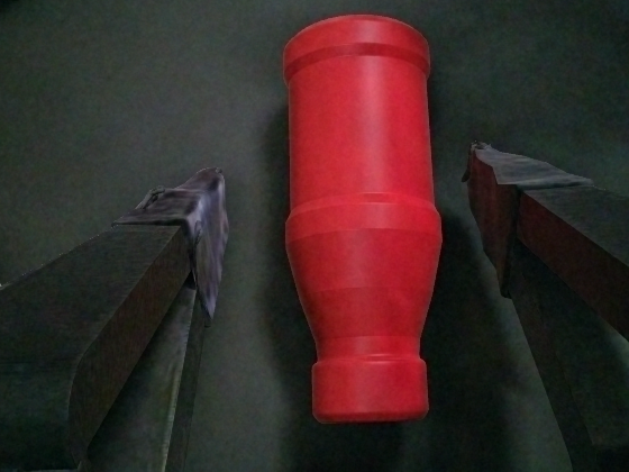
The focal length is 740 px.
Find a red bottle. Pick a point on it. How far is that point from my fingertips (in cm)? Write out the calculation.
Where the fingertips would meet: at (341, 170), depth ≈ 15.2 cm
Red bottle: at (340, 136), depth ≈ 13.7 cm
Forward = object depth − fingertip depth = 13.7 − 15.2 = -1.5 cm
Right of the fingertips ≈ -0.1 cm
Down from the fingertips ≈ -0.5 cm
Distance = √(forward² + right² + down²) = √((-1.5)² + (-0.1)² + (-0.5)²) = 1.6 cm
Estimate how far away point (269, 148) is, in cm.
16.6
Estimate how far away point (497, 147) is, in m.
0.164
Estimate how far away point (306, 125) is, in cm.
14.1
